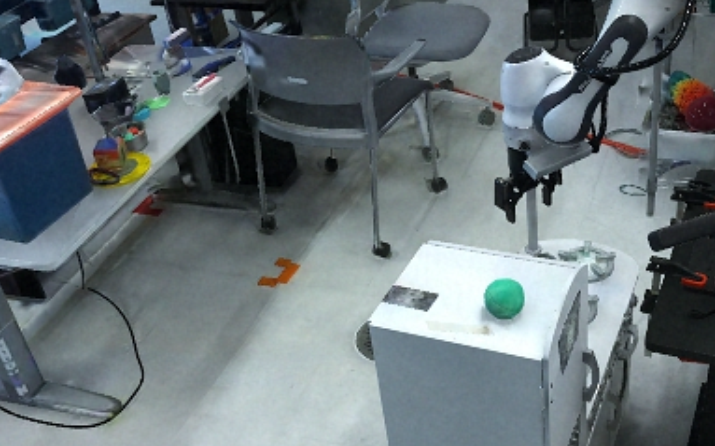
(1) For this image, determine the depth of the toy fridge @ [574, 325]. Tell me briefly.
Solution: 1.46m from the camera.
(2) Between the toy fridge @ [574, 325] and the spot at pixel [247, 290], how far is it? Tell me briefly.
Solution: approx 1.68m
(3) Camera distance of the green ball @ [510, 305]? Tell me briefly.
Solution: Depth: 1.40m.
(4) In three-dimensional space, how far apart are the spot at pixel [659, 404] and the green ball @ [510, 305]? Tell me briefly.
Solution: Straight line: 1.12m.
(5) Distance from camera to the spot at pixel [452, 303]: does it exceed 0.9m? Return a boolean.
Solution: true
(6) Can you estimate how far the spot at pixel [333, 195] is from the spot at pixel [340, 53]? Tell me briefly.
Solution: About 0.82m.
